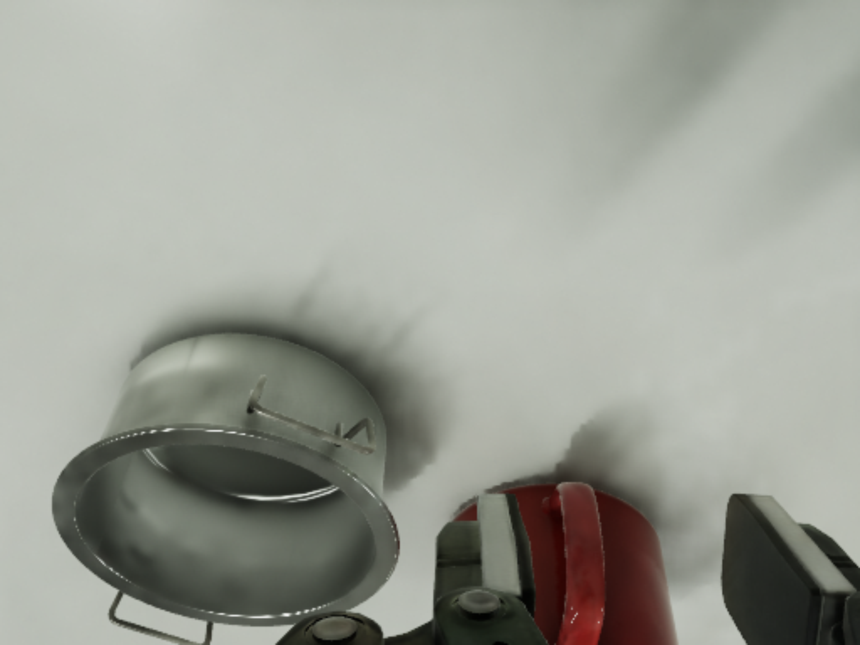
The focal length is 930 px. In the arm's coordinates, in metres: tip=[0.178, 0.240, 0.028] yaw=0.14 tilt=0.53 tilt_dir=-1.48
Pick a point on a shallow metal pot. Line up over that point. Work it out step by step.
Shallow metal pot: pixel (269, 528)
Going straight down, the gripper lands at: (578, 209)
Error right in the image ~ -0.095 m
Error up in the image ~ -0.129 m
Image right, in the arm's axes = (cos(yaw), sin(yaw)) = (cos(0.14), sin(0.14)) = (0.990, 0.140)
Image up, in the arm's axes = (-sin(yaw), cos(yaw)) = (-0.140, 0.990)
Move = error right * image right + error up * image up = -0.095 * (0.990, 0.140) + (-0.129) * (-0.140, 0.990) = (-0.076, -0.141) m
New position = tip + move = (0.178, 0.240) + (-0.076, -0.141) = (0.102, 0.099) m
Distance to move = sqrt((-0.076)**2 + (-0.141)**2) = 0.160 m
Lined up before moving (within 0.02 m)? 0.160 >= 0.02, so no
